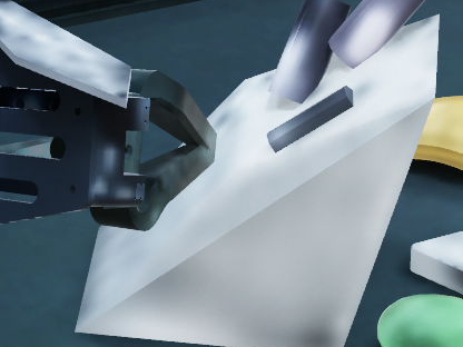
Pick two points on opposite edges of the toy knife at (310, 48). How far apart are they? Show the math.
Real size ≈ 1.9 cm
Edge pixels: (288, 40), (331, 57)
Apparent size = sqrt((331 - 288)^2 + (57 - 40)^2) = 46 px
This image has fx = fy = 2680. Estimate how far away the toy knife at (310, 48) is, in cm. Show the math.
Depth = focal length * real size / apparent size = 2680 * 1.9 / 46 = 110.7 cm
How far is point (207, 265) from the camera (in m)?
1.073
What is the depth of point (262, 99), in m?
1.101
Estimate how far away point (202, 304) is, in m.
1.086
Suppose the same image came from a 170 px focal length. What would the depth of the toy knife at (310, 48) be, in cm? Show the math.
Depth = focal length * real size / apparent size = 170 * 1.9 / 46 = 7.0 cm
